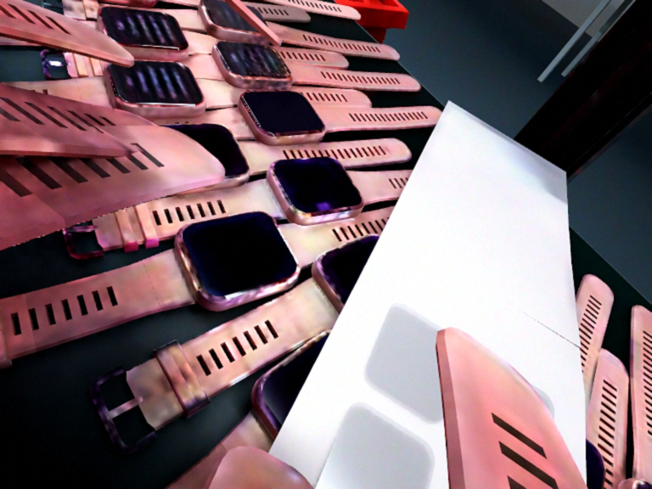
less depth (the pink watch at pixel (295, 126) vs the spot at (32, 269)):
The spot at (32, 269).
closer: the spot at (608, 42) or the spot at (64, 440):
The spot at (64, 440).
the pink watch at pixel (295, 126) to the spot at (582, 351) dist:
19 cm.
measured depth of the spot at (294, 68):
26 cm.
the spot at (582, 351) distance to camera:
21 cm.
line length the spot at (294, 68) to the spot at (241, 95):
6 cm.
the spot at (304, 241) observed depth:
18 cm.
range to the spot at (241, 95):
22 cm.
